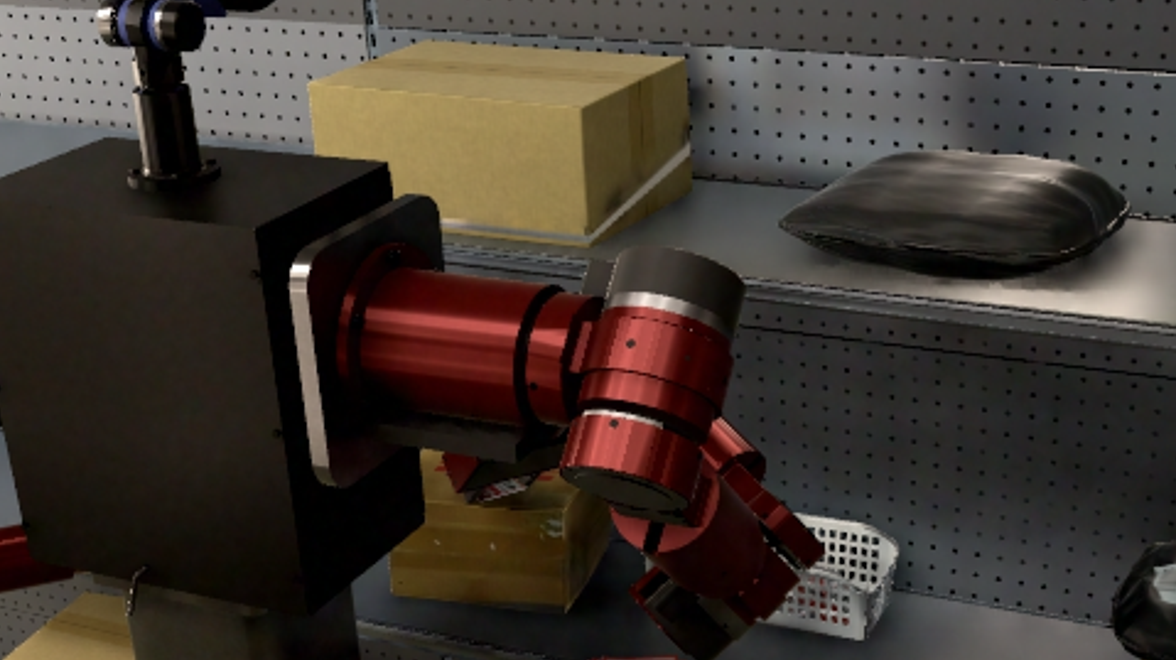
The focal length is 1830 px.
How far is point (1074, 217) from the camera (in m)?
1.551
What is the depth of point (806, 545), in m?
1.537
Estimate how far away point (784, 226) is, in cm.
163.9
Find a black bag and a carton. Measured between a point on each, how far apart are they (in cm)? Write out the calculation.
Black bag: at (1049, 207), depth ≈ 155.3 cm
Carton: at (457, 148), depth ≈ 173.7 cm
Difference in the image plane ≈ 52.6 cm
Depth difference = 173.7 − 155.3 = 18.4 cm
Total distance = √(difference in the image plane² + depth difference²) = √(52.6² + 18.4²) = 55.7 cm
